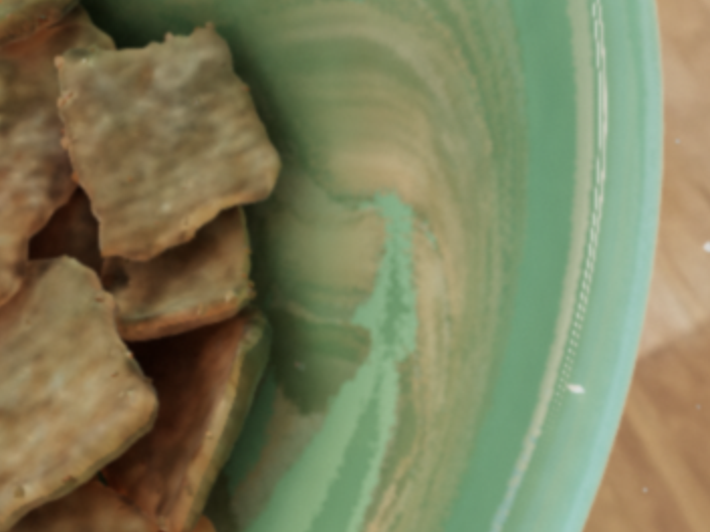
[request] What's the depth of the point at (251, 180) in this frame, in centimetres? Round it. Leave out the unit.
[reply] 17
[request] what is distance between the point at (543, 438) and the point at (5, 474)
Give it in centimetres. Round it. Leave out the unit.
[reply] 6
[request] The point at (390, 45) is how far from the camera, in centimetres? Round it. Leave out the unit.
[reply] 15
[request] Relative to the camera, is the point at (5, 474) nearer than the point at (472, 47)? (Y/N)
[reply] N
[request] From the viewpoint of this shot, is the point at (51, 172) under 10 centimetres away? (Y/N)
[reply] N
